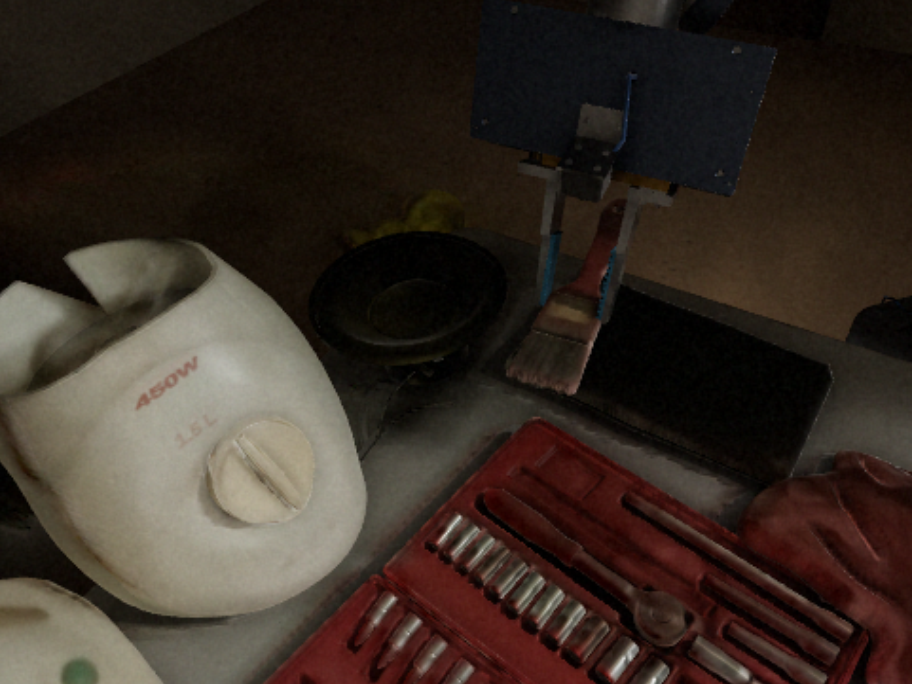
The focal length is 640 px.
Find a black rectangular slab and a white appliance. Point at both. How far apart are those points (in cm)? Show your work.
Black rectangular slab: pixel (687, 379), depth ≈ 44.8 cm
White appliance: pixel (198, 421), depth ≈ 28.3 cm
Gap in the image plane ≈ 25.6 cm
Depth gap = 44.8 - 28.3 = 16.5 cm
Distance = √(gap in the image plane² + depth gap²) = √(25.6² + 16.5²) = 30.5 cm
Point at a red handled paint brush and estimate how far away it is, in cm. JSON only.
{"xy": [573, 338], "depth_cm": 41.2}
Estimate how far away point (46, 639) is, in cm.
28.6
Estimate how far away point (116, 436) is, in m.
0.273
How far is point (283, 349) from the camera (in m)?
0.323
